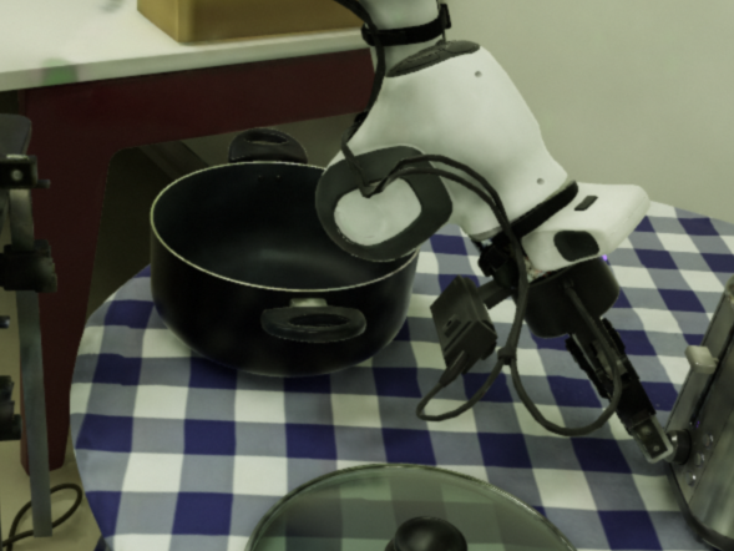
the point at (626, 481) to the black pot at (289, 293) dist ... 311 mm
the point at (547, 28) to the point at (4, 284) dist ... 1035 mm
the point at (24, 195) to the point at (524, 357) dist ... 472 mm
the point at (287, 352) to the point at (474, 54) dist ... 297 mm
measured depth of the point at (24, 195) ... 888 mm
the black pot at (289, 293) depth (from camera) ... 858 mm
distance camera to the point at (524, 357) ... 1006 mm
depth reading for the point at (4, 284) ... 924 mm
